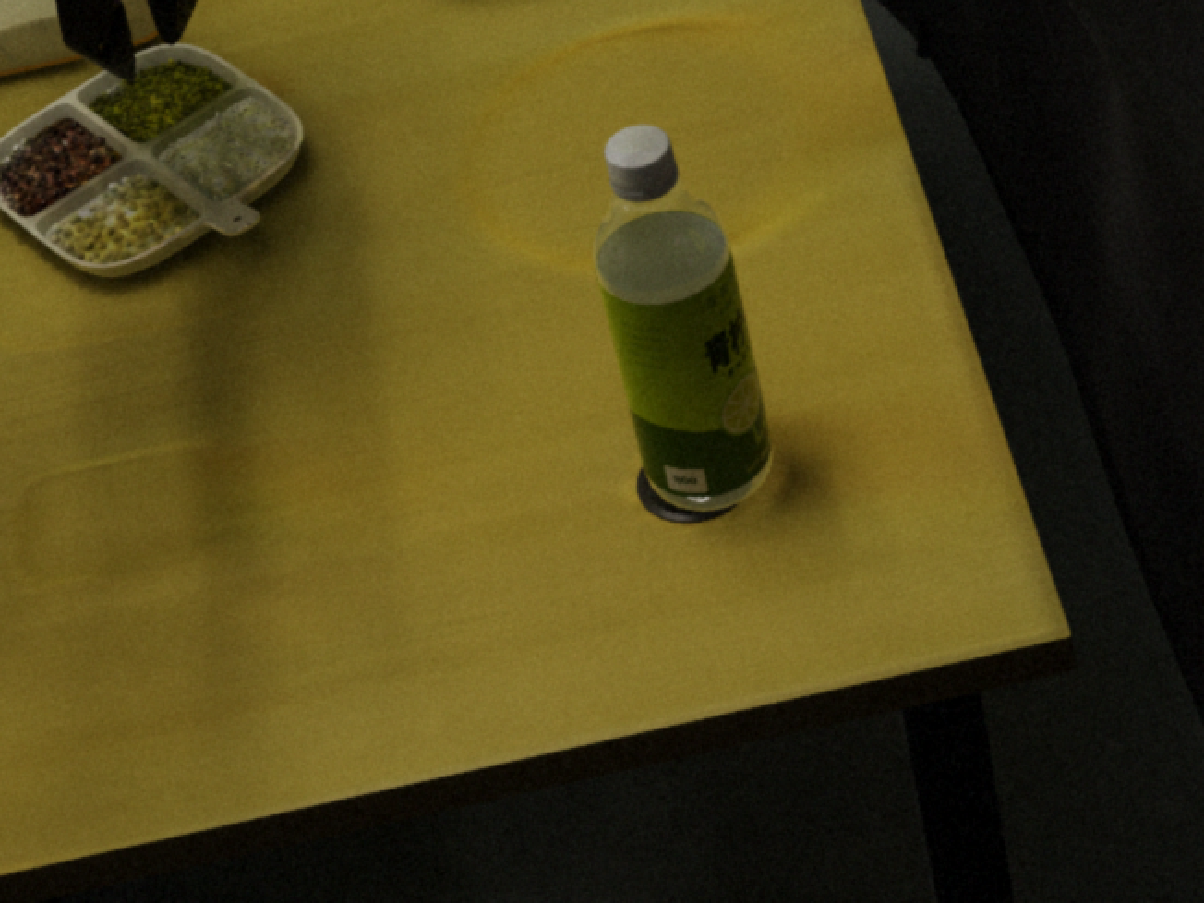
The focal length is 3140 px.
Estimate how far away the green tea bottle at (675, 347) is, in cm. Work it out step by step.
Physical size ≈ 6.3 cm
Edge pixels: (618, 362), (747, 330)
Apparent size = √((747 - 618)² + (362 - 330)²) = 133 px
Depth = focal length × physical size / apparent size = 3140 × 6.3 / 133 = 148.7 cm
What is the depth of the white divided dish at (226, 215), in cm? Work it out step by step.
Physical size ≈ 16.0 cm
Edge pixels: (37, 238), (269, 90)
Apparent size = √((269 - 37)² + (238 - 90)²) = 275 px
Depth = focal length × physical size / apparent size = 3140 × 16.0 / 275 = 182.7 cm
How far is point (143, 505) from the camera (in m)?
1.619
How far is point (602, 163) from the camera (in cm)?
175.3
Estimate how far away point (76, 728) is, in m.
1.513
